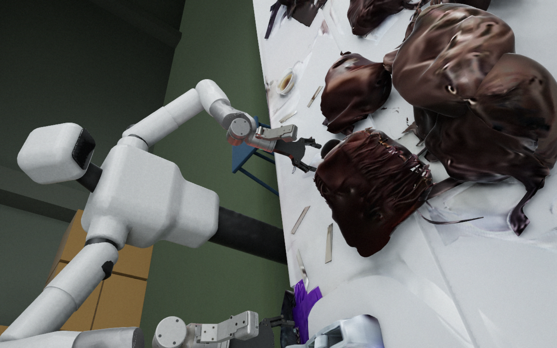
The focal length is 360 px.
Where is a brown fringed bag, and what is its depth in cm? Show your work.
Pixel: (397, 183)
Endpoints: (332, 218), (401, 144)
Apparent size = sqrt((401 - 332)^2 + (218 - 144)^2) = 101 px
Physical size ≈ 23.8 cm
Depth = focal length * physical size / apparent size = 360 * 23.8 / 101 = 84.8 cm
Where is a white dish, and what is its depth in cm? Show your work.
Pixel: (290, 71)
Endpoints: (280, 93), (293, 68)
Apparent size = sqrt((293 - 280)^2 + (93 - 68)^2) = 28 px
Physical size ≈ 11.6 cm
Depth = focal length * physical size / apparent size = 360 * 11.6 / 28 = 149.1 cm
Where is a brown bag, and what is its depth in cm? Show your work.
Pixel: (343, 89)
Endpoints: (340, 132), (367, 58)
Apparent size = sqrt((367 - 340)^2 + (132 - 58)^2) = 79 px
Physical size ≈ 22.5 cm
Depth = focal length * physical size / apparent size = 360 * 22.5 / 79 = 102.5 cm
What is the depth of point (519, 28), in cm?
81.4
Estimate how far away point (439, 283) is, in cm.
71.1
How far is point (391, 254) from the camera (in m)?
0.83
